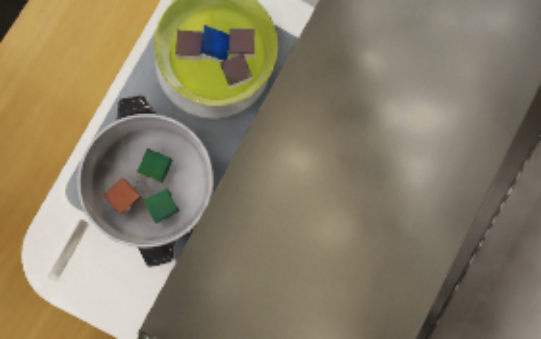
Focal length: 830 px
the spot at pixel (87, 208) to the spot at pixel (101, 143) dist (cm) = 6.6
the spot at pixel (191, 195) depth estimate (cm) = 83.8
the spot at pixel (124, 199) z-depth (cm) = 80.9
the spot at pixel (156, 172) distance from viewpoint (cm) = 81.2
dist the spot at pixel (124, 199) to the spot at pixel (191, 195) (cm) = 6.8
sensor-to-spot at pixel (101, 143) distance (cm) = 80.1
